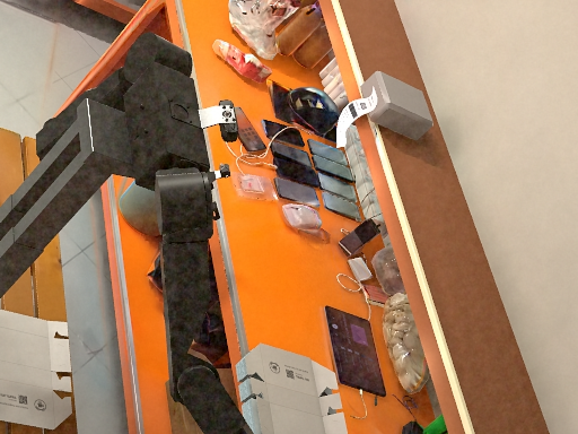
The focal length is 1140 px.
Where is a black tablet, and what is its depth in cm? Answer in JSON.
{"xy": [349, 335], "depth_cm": 322.1}
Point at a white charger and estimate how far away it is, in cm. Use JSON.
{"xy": [360, 272], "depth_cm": 343.5}
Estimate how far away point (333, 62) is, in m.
3.974
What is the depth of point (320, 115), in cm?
371.9
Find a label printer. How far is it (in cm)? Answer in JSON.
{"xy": [399, 115], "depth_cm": 330.0}
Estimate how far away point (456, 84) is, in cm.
358.3
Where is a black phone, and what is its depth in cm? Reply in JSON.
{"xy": [282, 172], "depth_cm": 348.5}
